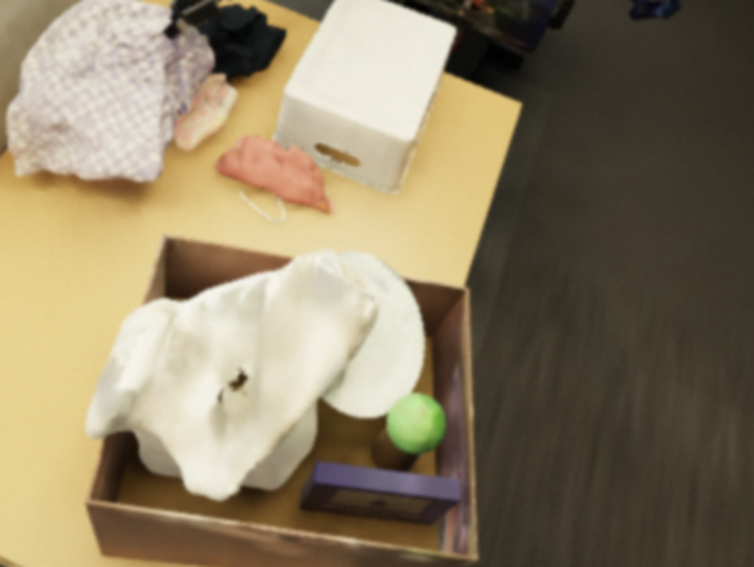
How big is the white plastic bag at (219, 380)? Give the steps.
Real size: about 32.1 cm
Edge pixels: (170, 475), (276, 271)
Size in pixels = sqrt((276 - 170)^2 + (475 - 271)^2) = 230 px
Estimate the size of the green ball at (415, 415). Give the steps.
Real size: about 7.7 cm
Edge pixels: (415, 392), (415, 454)
Size in pixels = 454 - 392 = 62 px
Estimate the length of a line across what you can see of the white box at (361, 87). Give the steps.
Real size: about 40.0 cm
Edge pixels: (330, 170), (395, 3)
Size in pixels = sqrt((395 - 330)^2 + (170 - 3)^2) = 179 px
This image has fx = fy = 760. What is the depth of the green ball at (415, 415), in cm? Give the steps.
Depth = focal length * real size / size in pixels = 760 * 7.7 / 62 = 94.4 cm
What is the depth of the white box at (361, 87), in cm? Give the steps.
Depth = focal length * real size / size in pixels = 760 * 40.0 / 179 = 169.8 cm
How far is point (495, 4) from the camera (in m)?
1.82
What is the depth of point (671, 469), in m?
2.10
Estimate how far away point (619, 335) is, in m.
2.33
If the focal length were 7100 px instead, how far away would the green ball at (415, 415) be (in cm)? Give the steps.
Depth = focal length * real size / size in pixels = 7100 * 7.7 / 62 = 881.8 cm
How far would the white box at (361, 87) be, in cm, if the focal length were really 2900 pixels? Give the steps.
Depth = focal length * real size / size in pixels = 2900 * 40.0 / 179 = 648.0 cm
